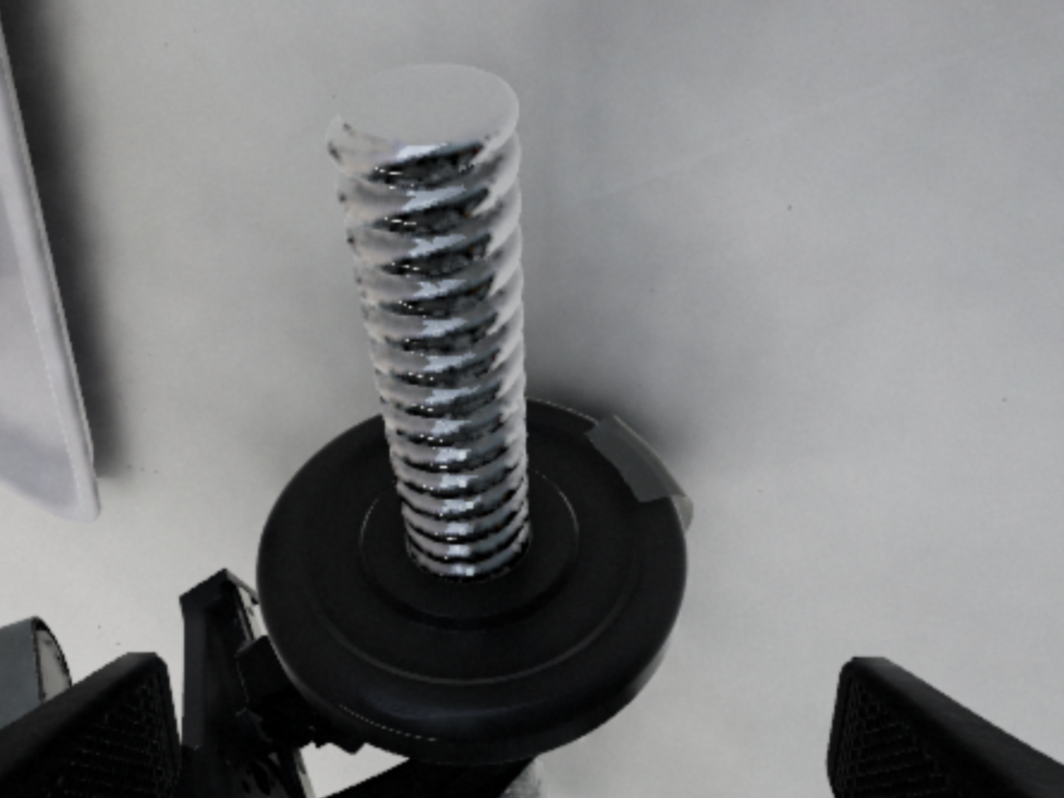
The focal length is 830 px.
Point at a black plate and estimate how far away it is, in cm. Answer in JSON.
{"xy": [536, 684], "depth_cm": 15.5}
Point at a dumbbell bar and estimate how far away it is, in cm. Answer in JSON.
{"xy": [460, 123], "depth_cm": 10.6}
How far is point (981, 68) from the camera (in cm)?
12.4
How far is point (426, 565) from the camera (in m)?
0.17
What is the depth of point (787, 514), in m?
0.20
